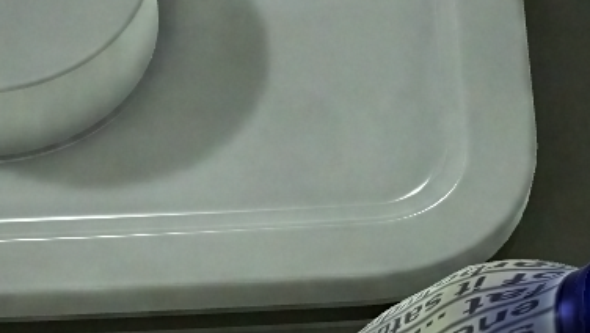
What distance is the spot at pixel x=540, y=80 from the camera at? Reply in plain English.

From the lens, the spot at pixel x=540, y=80 is about 24.2 inches away.

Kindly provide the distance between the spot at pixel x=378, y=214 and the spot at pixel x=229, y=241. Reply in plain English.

The direct distance between the spot at pixel x=378, y=214 and the spot at pixel x=229, y=241 works out to 0.9 inches.

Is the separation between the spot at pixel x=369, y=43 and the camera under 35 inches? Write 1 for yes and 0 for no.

1

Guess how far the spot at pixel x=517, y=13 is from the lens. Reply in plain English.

The range from the camera to the spot at pixel x=517, y=13 is 22.8 inches.

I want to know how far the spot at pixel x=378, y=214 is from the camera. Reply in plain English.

The distance from the camera to the spot at pixel x=378, y=214 is 22.0 inches.

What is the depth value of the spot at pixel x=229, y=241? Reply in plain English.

Looking through the camera, the spot at pixel x=229, y=241 is about 21.8 inches away.

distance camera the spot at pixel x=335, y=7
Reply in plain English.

In camera coordinates, the spot at pixel x=335, y=7 has a depth of 23.0 inches.

